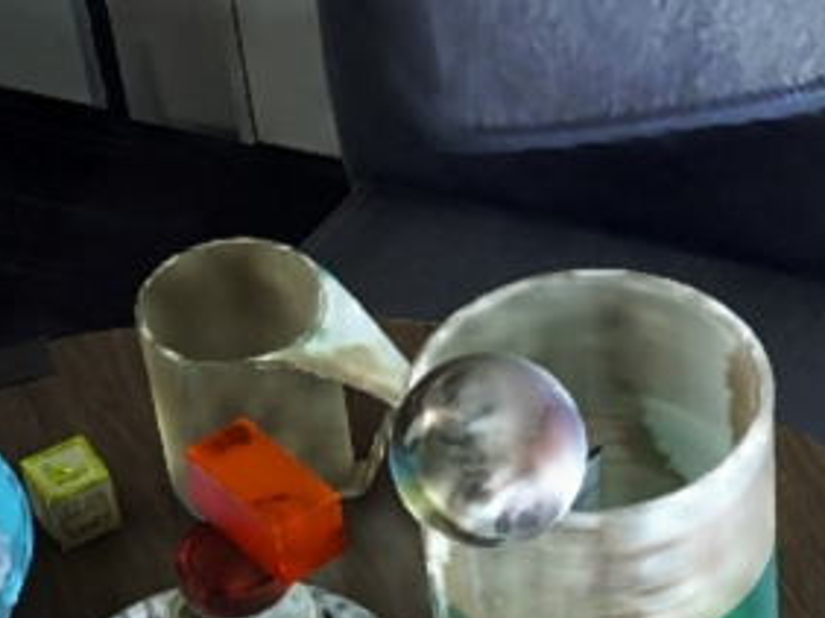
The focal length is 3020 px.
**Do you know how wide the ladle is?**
61 millimeters.

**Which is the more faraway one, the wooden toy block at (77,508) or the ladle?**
The wooden toy block.

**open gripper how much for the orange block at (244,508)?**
39 millimeters.

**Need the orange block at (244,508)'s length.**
67 millimeters.

